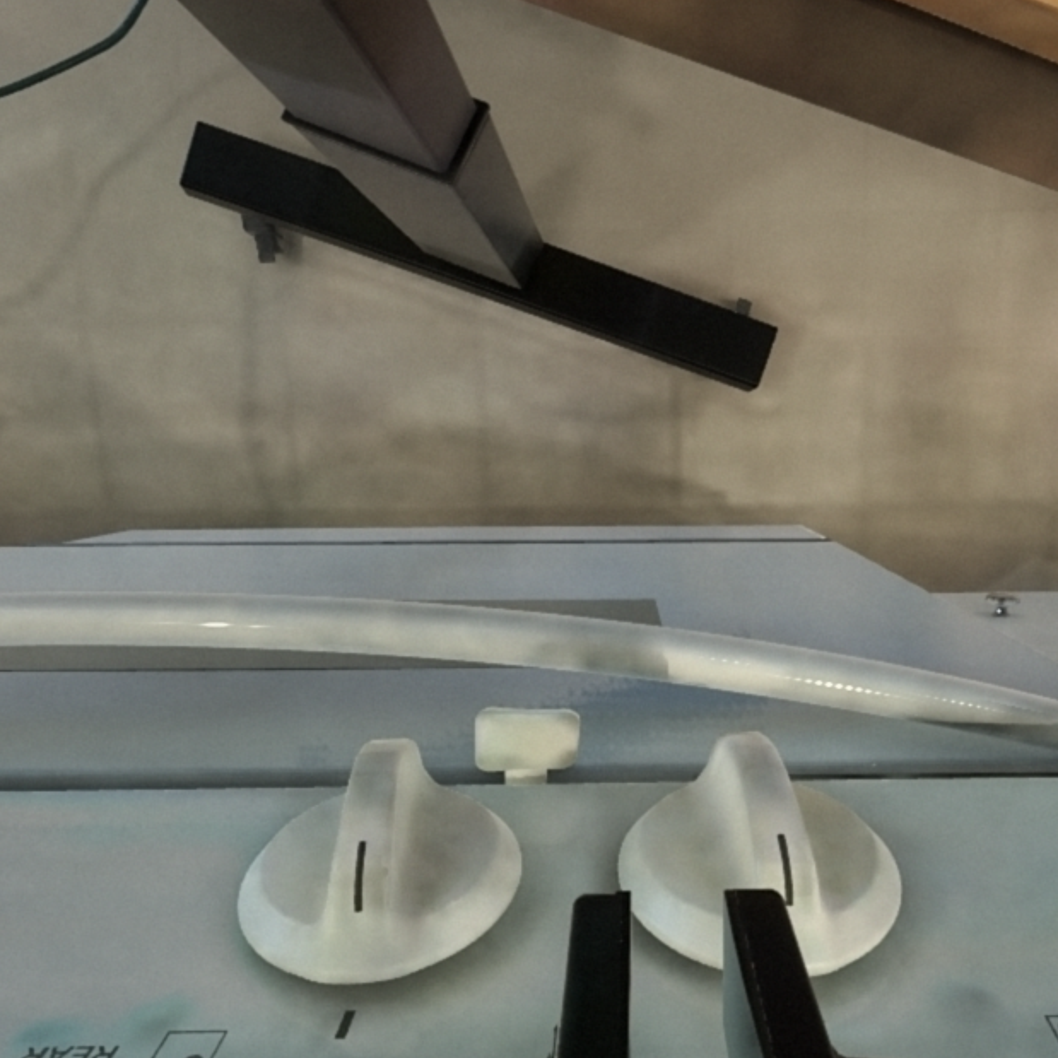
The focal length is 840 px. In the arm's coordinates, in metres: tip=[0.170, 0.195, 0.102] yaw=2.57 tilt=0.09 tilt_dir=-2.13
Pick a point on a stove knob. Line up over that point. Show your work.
Stove knob: at (404, 908)
Where the gripper would land: (648, 675)
Gap right in the picture ≈ -0.047 m
Gap up in the picture ≈ -0.016 m
Picture right, in the arm's axes = (cos(yaw), sin(yaw)) = (cos(2.57), sin(2.57)) = (-0.841, 0.541)
Picture up, in the arm's axes = (-sin(yaw), cos(yaw)) = (-0.541, -0.841)
Move = gap right * picture right + gap up * picture up = -0.047 * (-0.841, 0.541) + (-0.016) * (-0.541, -0.841) = (0.048, -0.012) m
New position = tip + move = (0.170, 0.195) + (0.048, -0.012) = (0.218, 0.183) m
Length of the move = sqrt(0.048^2 + (-0.012)^2) = 0.049 m
Lined up before moving (within 0.02 m)? 0.049 >= 0.02, so no
